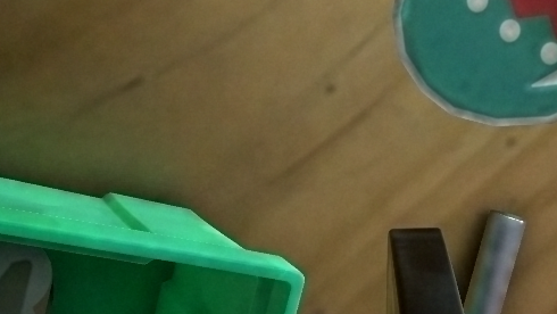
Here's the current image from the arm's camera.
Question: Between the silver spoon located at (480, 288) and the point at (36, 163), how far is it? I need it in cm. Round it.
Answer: About 10 centimetres

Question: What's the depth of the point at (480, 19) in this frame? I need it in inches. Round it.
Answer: About 10 inches

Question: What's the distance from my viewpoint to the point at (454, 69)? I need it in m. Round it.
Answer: About 0.26 metres

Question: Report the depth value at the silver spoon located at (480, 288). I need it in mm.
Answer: About 266 millimetres

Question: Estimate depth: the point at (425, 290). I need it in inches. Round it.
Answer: About 6 inches

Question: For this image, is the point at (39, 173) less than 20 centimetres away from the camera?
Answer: No

